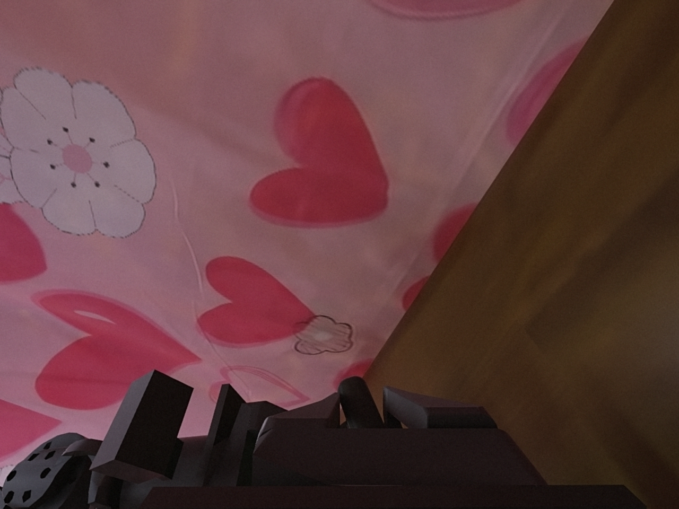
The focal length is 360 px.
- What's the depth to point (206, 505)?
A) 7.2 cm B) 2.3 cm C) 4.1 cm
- A
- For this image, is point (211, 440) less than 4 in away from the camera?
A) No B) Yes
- A
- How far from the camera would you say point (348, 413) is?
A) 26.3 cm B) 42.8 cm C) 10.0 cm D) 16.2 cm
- D
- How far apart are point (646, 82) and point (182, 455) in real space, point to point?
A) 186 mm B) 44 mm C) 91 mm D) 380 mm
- D
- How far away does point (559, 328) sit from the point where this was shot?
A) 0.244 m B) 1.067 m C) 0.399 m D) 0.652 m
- A
